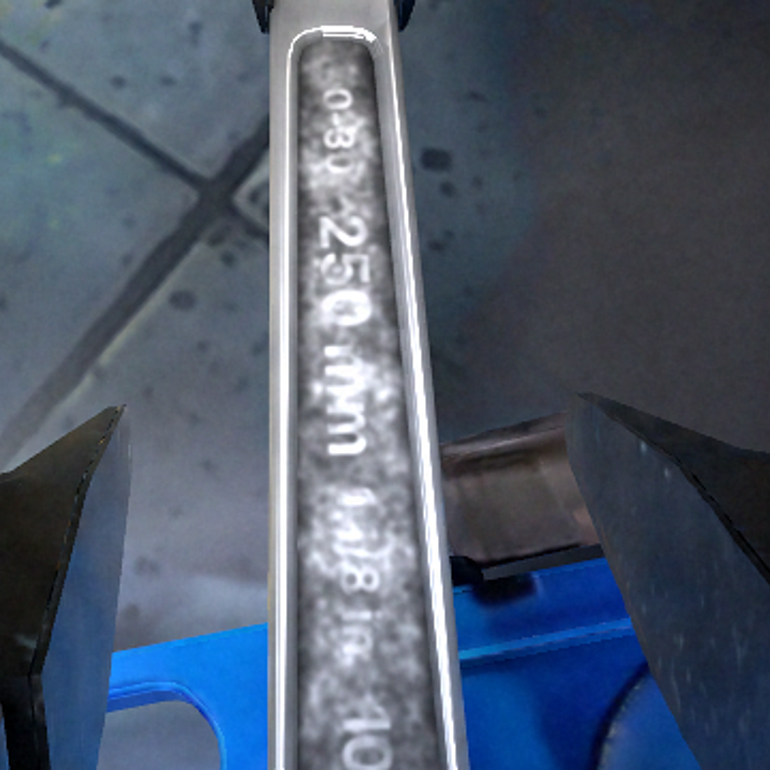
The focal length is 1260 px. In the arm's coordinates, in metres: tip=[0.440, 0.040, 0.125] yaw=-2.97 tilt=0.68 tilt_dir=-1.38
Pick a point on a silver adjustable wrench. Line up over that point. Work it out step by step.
Silver adjustable wrench: at (366, 377)
Going straight down, the gripper lands at: (333, 501)
Gap right in the picture ≈ 0.006 m
Gap up in the picture ≈ 0.017 m
Picture right, in the arm's axes = (cos(yaw), sin(yaw)) = (cos(-2.97), sin(-2.97)) = (-0.985, -0.171)
Picture up, in the arm's axes = (-sin(yaw), cos(yaw)) = (0.171, -0.985)
Move = gap right × picture right + gap up × picture up = 0.006 × (-0.985, -0.171) + 0.017 × (0.171, -0.985) = (-0.003, -0.018) m
Target = tip + move = (0.440, 0.040) + (-0.003, -0.018) = (0.437, 0.022) m
Distance to move = √((-0.003)² + (-0.018)²) = 0.018 m
Lined up to begin with (within 0.02 m)? 0.018 < 0.02, so yes
